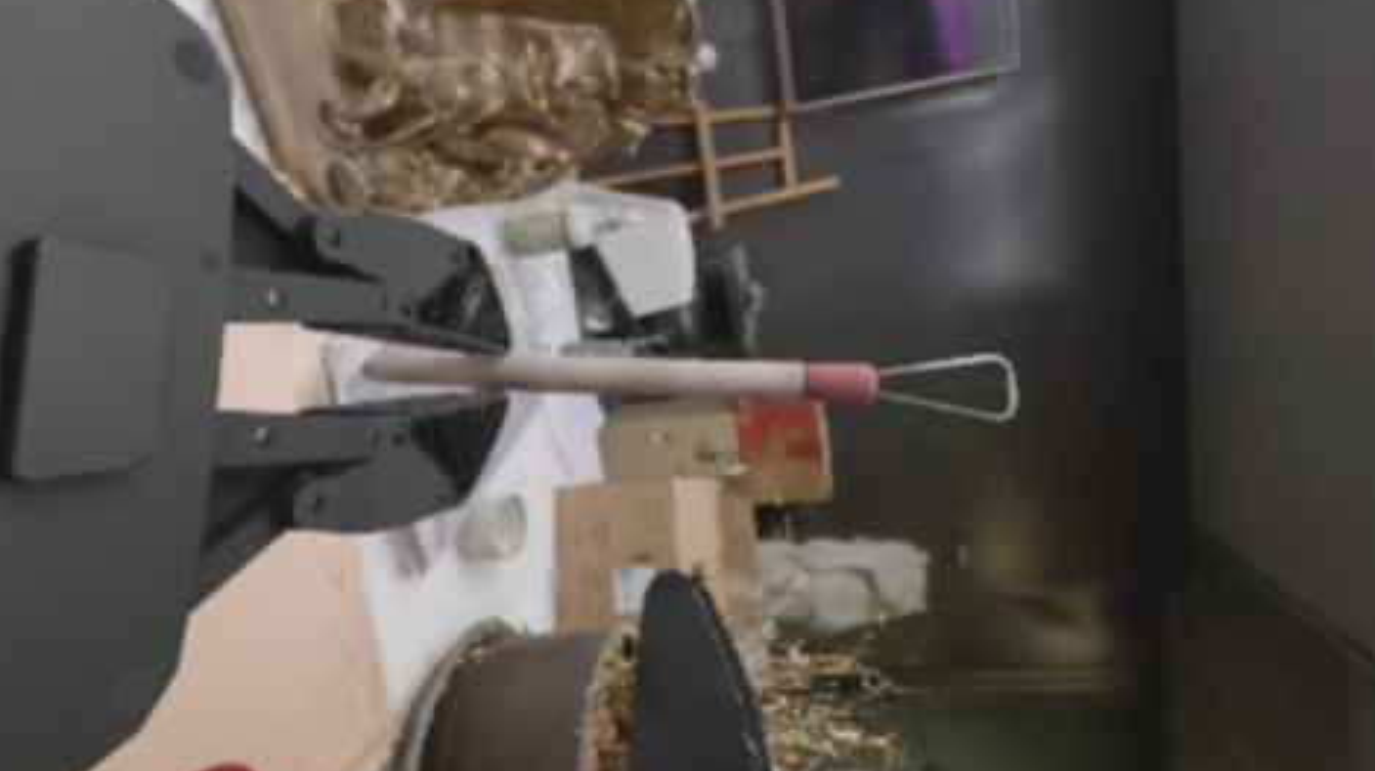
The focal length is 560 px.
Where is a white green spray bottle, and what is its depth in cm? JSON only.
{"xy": [535, 238], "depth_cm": 87.2}
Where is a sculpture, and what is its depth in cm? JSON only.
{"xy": [543, 77], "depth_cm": 66.7}
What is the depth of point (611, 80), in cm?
73.3
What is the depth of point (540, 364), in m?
0.183
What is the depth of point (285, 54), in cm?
51.9
